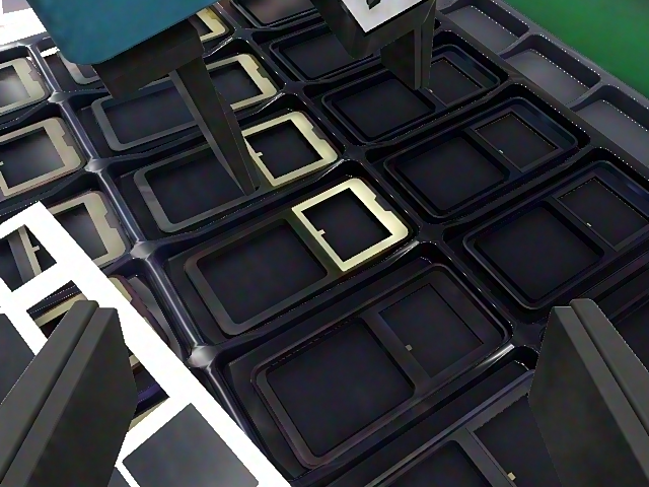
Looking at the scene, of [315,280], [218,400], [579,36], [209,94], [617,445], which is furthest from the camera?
[579,36]

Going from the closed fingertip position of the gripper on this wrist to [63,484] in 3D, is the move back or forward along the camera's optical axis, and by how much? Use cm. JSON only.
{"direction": "back", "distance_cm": 2.5}

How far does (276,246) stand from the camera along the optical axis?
0.279 meters

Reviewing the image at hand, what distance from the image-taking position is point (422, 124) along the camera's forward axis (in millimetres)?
328

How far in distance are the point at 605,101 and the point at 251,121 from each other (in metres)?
0.227

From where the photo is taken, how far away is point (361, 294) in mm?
263

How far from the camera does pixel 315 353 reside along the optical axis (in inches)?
9.64

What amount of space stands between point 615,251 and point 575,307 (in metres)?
0.208

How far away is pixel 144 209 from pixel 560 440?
244 mm

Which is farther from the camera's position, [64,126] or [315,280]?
[64,126]

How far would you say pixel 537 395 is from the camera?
10.1cm

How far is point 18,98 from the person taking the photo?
342 millimetres

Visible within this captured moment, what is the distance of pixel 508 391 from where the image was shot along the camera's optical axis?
0.757 ft

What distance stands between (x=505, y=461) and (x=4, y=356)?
203 millimetres

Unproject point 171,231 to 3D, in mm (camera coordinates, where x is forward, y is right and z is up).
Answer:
(276, -74, 6)

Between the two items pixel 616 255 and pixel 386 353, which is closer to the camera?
pixel 386 353

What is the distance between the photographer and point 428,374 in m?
0.240

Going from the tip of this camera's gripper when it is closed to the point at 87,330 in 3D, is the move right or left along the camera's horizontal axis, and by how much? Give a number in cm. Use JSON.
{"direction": "left", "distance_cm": 3.9}

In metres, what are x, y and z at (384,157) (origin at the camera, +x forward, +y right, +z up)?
(0.315, 0.033, 0.047)

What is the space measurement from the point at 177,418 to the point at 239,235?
0.305ft

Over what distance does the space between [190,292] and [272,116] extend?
4.94 inches

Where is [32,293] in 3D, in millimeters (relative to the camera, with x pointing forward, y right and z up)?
(249, -128, -22)

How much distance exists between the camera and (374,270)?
0.871 feet

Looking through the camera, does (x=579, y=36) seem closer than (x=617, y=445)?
No

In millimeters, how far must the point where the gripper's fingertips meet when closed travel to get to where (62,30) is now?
91

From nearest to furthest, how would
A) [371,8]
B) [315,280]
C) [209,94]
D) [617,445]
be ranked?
[617,445] < [371,8] < [209,94] < [315,280]

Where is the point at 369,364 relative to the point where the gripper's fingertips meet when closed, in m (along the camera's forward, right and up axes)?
(0.141, 0.018, -0.032)
